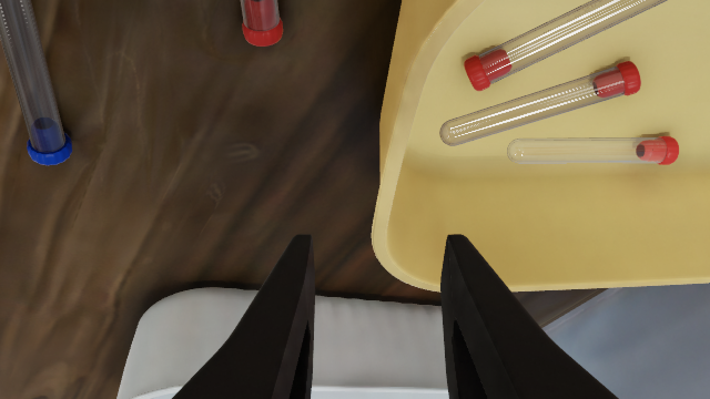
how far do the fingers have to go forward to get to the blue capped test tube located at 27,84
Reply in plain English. Looking down the gripper's axis, the fingertips are behind the blue capped test tube located at 27,84 by 101 mm.
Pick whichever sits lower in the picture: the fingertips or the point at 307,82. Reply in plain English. In the picture, the fingertips appear lower than the point at 307,82.
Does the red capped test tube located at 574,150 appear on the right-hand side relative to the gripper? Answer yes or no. Yes.
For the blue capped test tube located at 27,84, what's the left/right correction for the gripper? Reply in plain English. The left/right gap between the gripper fingers and the blue capped test tube located at 27,84 measures 116 mm left.
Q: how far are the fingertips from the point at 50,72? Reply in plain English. From the end effector fingertips to the point at 50,72 it is 164 mm.
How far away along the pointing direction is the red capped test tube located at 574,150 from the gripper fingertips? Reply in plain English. Depth-wise, along the approach, the red capped test tube located at 574,150 lies in front of the fingers by 138 mm.
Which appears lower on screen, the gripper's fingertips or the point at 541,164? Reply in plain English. The gripper's fingertips are lower in the image.
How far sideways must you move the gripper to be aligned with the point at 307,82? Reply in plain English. Lining my fingers up with the point at 307,82 takes a sideways move of 23 mm left.
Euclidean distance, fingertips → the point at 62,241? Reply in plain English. Measured from the fingertips, the point at 62,241 is 236 mm away.
